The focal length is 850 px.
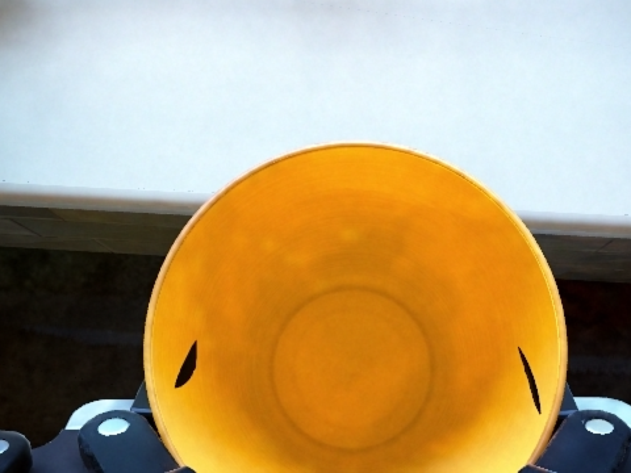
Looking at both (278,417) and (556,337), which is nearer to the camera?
(556,337)

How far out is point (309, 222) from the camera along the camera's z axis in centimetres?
19.8

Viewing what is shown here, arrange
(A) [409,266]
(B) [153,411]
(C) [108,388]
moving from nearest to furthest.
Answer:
1. (B) [153,411]
2. (A) [409,266]
3. (C) [108,388]

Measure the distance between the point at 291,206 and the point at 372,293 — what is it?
60 mm

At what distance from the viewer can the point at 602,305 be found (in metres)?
0.547

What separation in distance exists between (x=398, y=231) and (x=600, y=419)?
0.234ft

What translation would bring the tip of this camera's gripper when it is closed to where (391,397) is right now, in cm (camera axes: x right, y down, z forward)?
(1.1, 1.7, 3.0)

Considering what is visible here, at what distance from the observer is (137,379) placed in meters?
0.553

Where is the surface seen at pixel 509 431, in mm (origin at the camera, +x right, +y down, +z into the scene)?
(38, 39, 167)

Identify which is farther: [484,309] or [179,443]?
[484,309]

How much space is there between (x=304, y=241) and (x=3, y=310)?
16.29 inches

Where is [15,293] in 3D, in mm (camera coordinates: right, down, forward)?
(-197, 38, 568)

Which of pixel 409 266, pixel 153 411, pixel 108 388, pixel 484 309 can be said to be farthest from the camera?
pixel 108 388

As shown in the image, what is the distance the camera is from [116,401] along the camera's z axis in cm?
16.6

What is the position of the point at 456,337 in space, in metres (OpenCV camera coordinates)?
(0.037, 0.026, 0.222)

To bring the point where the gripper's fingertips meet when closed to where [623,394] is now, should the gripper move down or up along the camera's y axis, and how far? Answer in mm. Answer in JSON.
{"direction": "down", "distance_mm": 75}

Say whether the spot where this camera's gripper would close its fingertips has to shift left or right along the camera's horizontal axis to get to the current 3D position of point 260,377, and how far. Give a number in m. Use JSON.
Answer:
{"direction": "left", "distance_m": 0.024}

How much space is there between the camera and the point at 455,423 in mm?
210

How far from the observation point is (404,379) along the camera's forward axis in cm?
23.0

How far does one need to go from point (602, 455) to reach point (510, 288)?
4.6 cm

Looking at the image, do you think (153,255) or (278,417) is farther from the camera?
(153,255)

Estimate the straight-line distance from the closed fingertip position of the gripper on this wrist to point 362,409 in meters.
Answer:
0.036

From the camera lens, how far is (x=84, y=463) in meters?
0.144

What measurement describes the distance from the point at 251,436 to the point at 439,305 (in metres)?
0.060

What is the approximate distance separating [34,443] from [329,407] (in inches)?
14.80

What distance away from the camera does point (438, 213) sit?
7.10 inches

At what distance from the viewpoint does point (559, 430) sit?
0.143 meters
